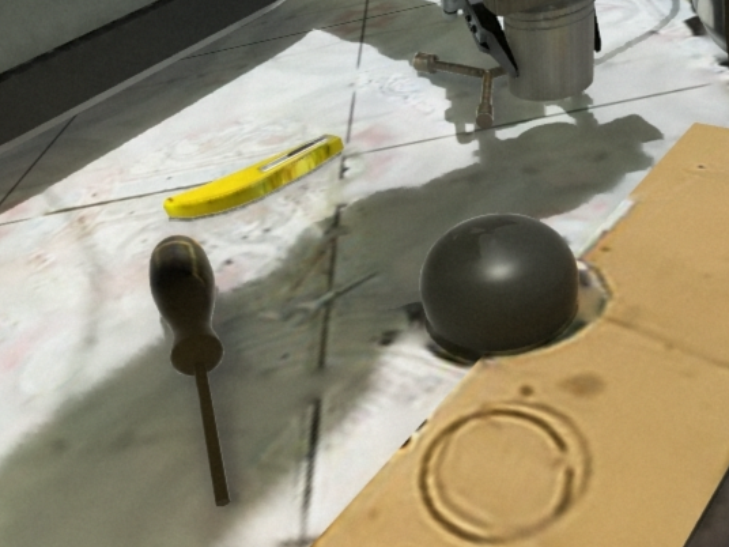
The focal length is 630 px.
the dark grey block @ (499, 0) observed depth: 14.1 inches.
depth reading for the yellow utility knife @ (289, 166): 18.3 inches.
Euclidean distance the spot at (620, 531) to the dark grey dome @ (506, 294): 4.3 inches.
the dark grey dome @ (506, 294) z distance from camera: 11.0 inches.
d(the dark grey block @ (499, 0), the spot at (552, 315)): 7.3 inches.
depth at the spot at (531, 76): 15.3 inches.
